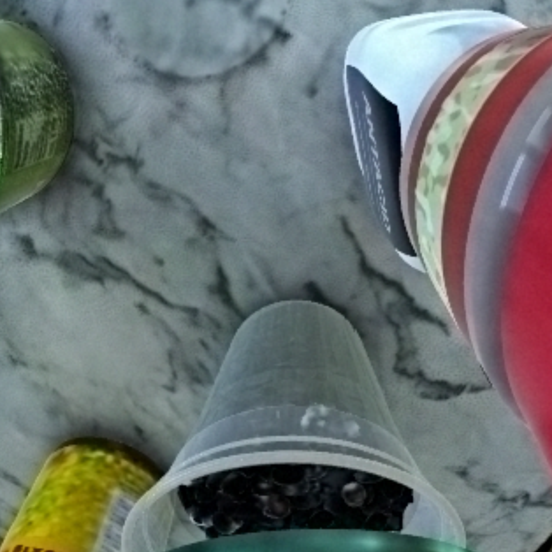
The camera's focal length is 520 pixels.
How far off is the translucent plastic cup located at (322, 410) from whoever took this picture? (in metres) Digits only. 0.14
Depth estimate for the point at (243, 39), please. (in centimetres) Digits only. 19
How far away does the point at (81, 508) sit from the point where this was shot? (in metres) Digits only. 0.22
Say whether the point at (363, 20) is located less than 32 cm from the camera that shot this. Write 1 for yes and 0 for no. 1
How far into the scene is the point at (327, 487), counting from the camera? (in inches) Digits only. 6
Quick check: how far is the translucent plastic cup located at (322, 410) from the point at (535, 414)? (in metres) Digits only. 0.11
